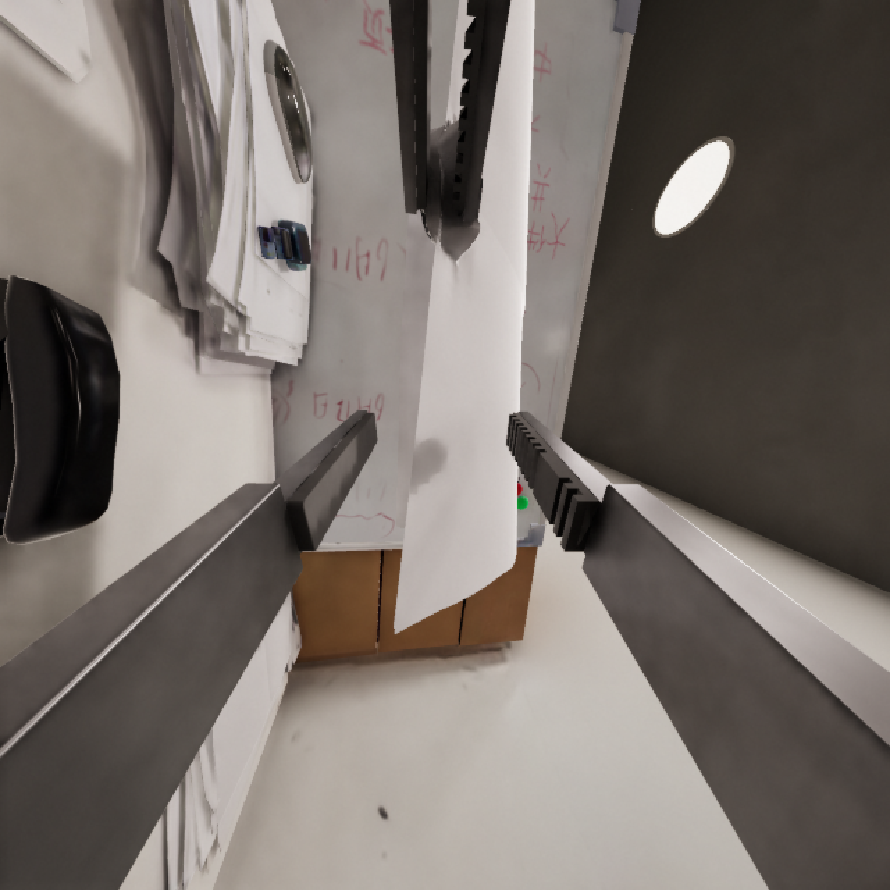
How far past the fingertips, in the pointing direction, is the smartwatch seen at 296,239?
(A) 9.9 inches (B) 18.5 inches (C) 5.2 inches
(A) 9.9 inches

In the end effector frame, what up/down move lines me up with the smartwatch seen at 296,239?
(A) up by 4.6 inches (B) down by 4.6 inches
(A) up by 4.6 inches

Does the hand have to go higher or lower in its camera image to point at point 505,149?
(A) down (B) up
(B) up

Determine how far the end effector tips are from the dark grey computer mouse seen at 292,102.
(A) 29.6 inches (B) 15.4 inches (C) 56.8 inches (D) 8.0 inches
(B) 15.4 inches

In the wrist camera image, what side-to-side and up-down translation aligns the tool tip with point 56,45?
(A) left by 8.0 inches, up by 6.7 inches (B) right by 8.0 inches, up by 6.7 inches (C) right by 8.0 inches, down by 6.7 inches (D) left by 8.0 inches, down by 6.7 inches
(A) left by 8.0 inches, up by 6.7 inches

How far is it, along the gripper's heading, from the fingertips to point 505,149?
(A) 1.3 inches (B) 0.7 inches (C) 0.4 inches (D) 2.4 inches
(D) 2.4 inches

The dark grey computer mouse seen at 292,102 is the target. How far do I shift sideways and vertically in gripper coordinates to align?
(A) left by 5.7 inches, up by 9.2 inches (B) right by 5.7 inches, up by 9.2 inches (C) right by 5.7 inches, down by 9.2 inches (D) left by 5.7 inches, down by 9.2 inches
(A) left by 5.7 inches, up by 9.2 inches

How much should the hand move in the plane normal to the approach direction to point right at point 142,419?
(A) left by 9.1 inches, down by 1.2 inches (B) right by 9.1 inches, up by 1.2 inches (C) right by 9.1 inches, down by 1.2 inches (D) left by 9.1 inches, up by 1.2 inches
(A) left by 9.1 inches, down by 1.2 inches

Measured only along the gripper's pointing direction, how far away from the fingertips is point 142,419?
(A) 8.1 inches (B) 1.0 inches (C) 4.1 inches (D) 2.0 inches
(C) 4.1 inches

